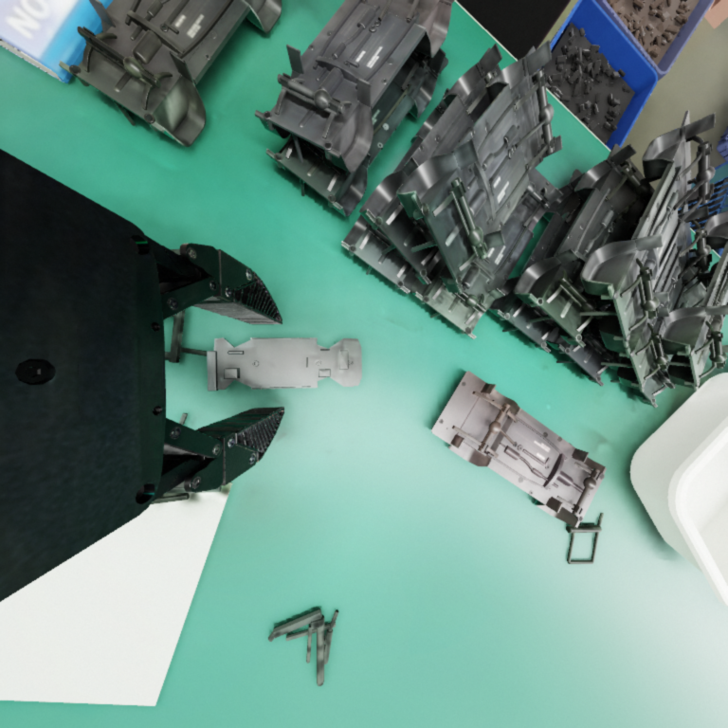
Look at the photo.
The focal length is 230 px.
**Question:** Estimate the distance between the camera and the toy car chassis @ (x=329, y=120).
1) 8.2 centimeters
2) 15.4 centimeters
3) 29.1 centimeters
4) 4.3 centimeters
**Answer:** 2)

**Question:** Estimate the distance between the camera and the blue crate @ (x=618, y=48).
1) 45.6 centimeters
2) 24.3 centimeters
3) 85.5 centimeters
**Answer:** 3)

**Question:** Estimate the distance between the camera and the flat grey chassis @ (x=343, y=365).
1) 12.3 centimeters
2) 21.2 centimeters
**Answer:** 2)

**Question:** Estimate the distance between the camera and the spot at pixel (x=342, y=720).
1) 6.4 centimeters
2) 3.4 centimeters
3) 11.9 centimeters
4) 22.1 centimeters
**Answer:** 4)

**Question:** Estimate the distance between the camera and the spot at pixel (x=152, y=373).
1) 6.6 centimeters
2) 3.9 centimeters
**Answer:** 1)

